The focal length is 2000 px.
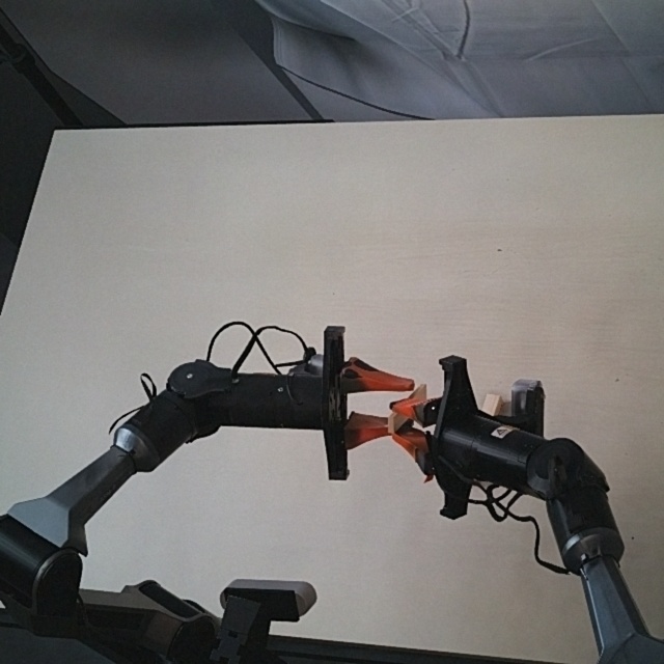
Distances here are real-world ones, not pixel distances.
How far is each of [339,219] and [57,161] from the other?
470 mm

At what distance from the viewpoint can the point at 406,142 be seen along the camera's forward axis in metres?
2.59

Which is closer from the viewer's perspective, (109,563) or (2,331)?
(109,563)

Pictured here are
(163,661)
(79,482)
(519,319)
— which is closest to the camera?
(79,482)

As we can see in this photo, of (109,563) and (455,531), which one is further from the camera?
(109,563)

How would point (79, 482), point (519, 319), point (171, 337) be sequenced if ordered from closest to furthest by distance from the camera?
point (79, 482), point (519, 319), point (171, 337)

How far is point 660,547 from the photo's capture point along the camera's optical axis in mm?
2211

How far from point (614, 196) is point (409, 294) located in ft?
0.92

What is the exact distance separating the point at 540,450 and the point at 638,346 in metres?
0.50

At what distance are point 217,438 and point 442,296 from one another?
1.094 feet

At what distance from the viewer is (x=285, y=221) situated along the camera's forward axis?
8.554ft

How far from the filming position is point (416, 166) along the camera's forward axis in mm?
2563

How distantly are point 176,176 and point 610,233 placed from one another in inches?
24.87

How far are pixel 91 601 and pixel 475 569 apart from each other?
0.46 metres

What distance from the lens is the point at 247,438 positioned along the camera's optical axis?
2486 mm

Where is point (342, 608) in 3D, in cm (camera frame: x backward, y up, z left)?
(-233.2, -32.2, -1.3)

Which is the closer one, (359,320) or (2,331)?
(359,320)

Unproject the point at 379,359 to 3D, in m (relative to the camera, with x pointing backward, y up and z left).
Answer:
(-2.460, -0.034, -0.058)

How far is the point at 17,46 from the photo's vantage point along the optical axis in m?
2.81

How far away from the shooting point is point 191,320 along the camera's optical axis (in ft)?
8.53

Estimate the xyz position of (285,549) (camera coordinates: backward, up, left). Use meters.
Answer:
(-2.396, -0.260, 0.055)

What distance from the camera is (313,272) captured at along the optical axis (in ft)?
8.38

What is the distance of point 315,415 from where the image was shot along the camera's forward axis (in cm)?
205.6
